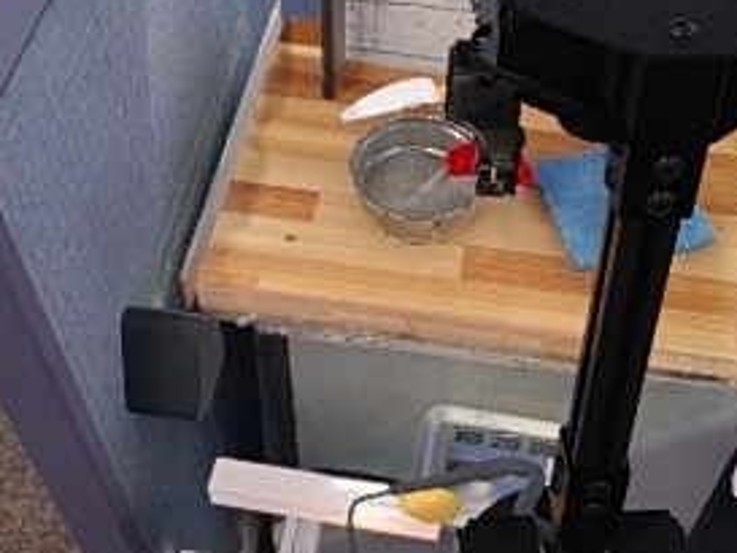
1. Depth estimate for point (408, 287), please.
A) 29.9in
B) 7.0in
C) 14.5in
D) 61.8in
A) 29.9in
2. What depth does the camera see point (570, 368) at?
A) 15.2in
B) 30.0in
B) 30.0in
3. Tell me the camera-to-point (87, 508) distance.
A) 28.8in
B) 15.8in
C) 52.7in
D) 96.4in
A) 28.8in
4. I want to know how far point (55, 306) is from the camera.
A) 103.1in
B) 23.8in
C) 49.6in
B) 23.8in
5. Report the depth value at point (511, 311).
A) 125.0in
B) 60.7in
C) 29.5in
C) 29.5in
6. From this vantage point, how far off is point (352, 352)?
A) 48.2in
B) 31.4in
B) 31.4in
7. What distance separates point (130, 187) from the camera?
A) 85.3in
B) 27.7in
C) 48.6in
B) 27.7in
